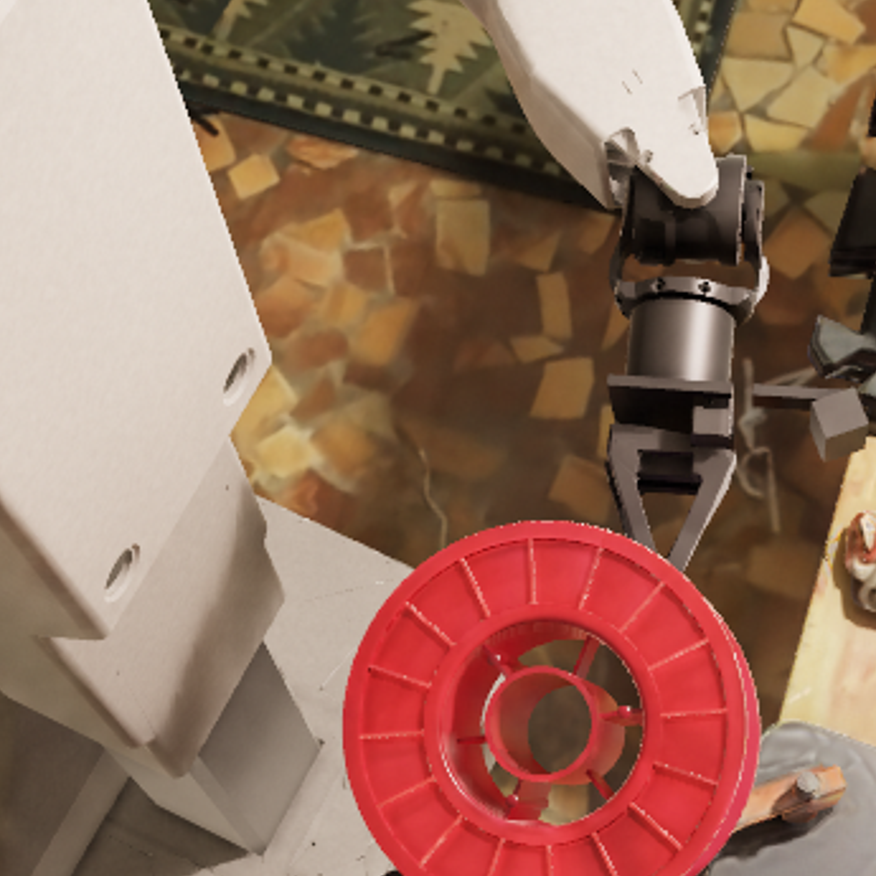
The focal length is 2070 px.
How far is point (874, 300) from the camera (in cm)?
153.2
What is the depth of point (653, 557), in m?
0.998
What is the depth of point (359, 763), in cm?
100.7
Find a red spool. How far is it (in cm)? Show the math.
Pixel: (425, 826)
Opposite edges: (403, 874), (692, 585)
Size in pixels = √((692 - 403)² + (874 - 585)²) = 409 px
Physical size ≈ 19.7 cm
Depth = focal length · physical size / size in pixels = 2070 · 19.7 / 409 = 99.7 cm
